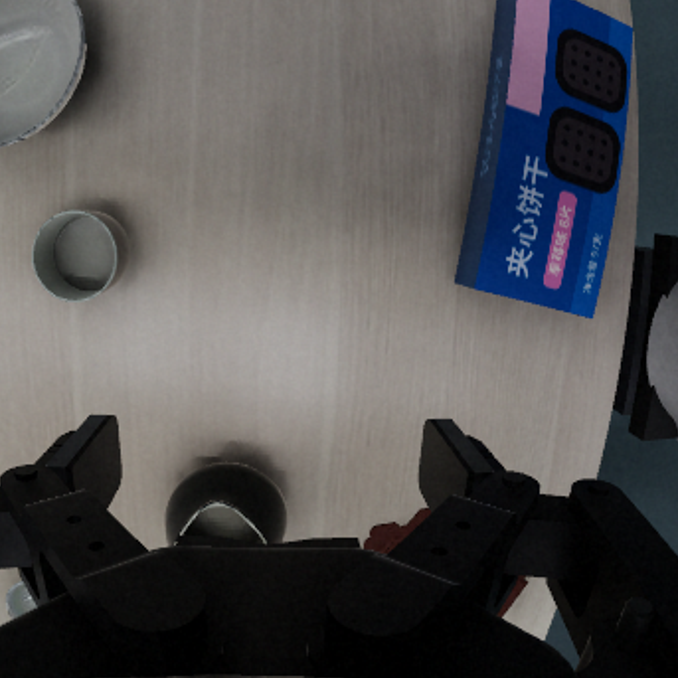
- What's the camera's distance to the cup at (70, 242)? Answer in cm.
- About 33.8cm
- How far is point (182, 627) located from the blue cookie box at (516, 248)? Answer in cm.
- About 32.9cm
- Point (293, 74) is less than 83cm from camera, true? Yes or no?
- Yes
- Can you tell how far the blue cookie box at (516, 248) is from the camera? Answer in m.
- About 0.341m
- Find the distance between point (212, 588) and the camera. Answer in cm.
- About 7.2cm
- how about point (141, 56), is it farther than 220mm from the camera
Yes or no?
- Yes
